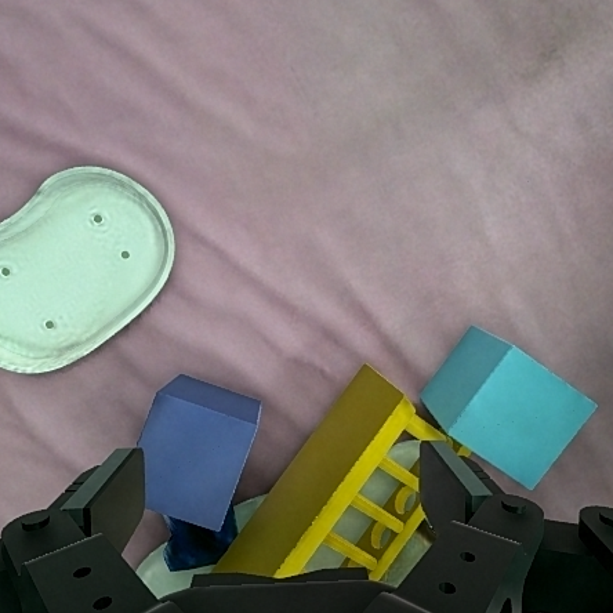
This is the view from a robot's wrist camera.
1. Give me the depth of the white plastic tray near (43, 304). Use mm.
336 millimetres
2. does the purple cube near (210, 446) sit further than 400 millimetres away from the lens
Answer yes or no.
no
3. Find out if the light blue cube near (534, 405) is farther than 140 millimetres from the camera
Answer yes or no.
yes
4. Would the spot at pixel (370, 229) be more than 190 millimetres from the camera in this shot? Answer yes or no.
yes
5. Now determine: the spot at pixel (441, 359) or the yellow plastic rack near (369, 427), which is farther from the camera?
the spot at pixel (441, 359)
